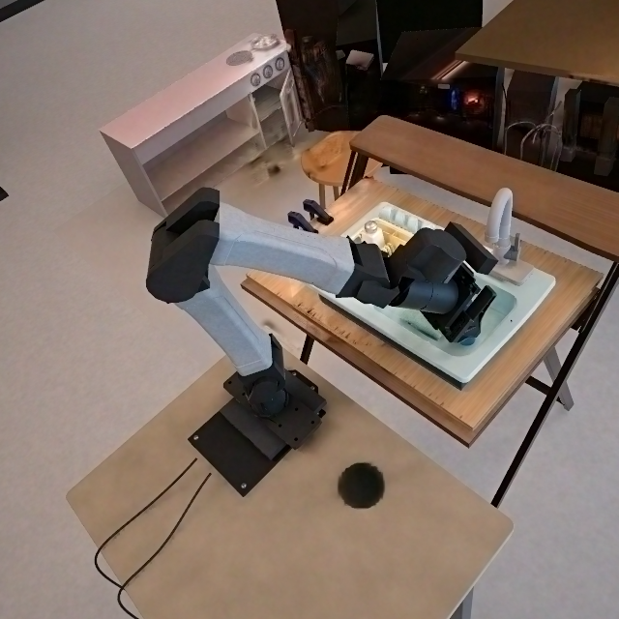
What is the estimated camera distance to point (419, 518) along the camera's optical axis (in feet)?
2.65

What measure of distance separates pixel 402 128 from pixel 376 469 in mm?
795

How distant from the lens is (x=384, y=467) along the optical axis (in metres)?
0.87

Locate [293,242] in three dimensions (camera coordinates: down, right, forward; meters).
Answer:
(-0.083, -0.020, 0.665)

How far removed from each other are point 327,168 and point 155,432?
120.1 cm

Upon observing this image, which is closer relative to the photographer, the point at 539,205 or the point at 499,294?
the point at 499,294

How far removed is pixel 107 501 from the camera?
932 mm

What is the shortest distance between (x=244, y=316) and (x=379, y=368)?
315 mm

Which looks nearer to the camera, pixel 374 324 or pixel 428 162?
pixel 374 324

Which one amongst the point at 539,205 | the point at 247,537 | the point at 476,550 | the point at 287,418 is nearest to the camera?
the point at 476,550

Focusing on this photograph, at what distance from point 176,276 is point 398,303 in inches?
11.91

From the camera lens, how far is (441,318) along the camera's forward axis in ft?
2.66

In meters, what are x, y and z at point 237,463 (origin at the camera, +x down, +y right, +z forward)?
(0.263, -0.123, 0.916)

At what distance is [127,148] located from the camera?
237.3 centimetres

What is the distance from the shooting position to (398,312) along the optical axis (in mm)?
1001

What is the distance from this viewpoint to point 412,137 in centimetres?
122.7

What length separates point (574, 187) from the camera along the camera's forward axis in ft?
3.34

